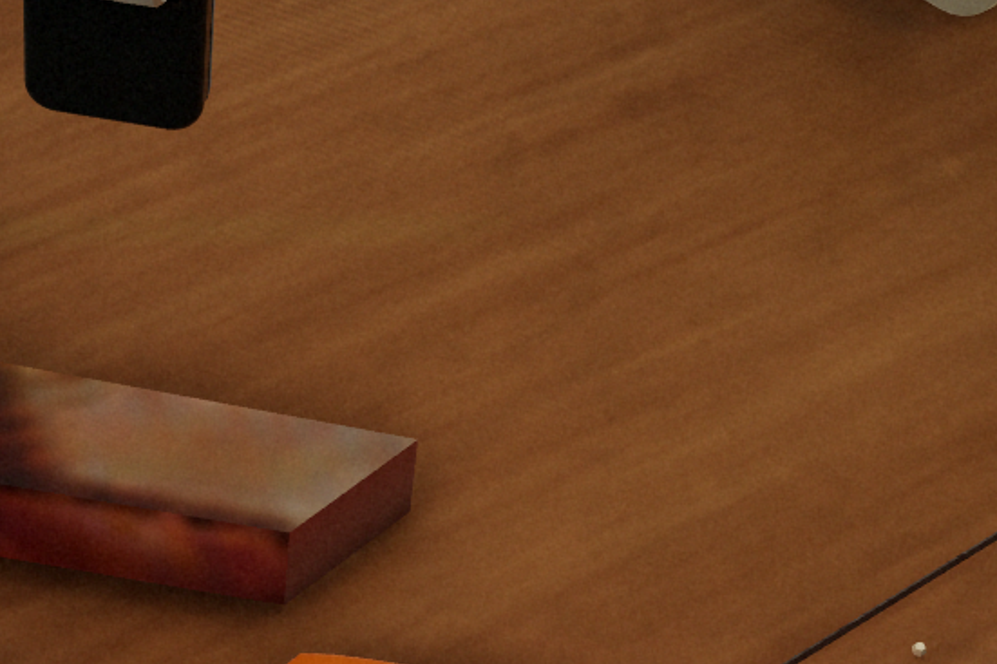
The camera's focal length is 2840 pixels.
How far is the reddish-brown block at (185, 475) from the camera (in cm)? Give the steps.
Actual span ≈ 2.6 cm
Edge pixels: (167, 584), (199, 399)
Span in the image = √((199 − 167)² + (584 − 399)²) = 188 px
Depth = focal length × actual span ÷ span in the image = 2840 × 2.6 ÷ 188 = 39.3 cm
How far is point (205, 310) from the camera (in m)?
0.438
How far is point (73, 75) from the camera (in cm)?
33.9
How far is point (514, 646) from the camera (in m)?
0.396
